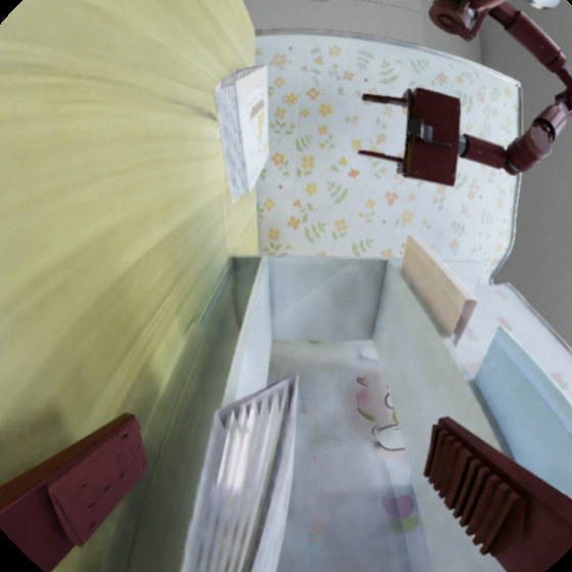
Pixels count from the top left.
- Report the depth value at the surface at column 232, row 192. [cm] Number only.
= 35.8
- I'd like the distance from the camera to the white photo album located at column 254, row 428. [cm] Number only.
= 12.8
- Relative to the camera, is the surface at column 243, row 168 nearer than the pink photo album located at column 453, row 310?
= no
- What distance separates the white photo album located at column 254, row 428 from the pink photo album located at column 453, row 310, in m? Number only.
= 0.189
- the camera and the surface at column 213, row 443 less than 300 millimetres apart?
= yes
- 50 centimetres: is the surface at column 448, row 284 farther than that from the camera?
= no
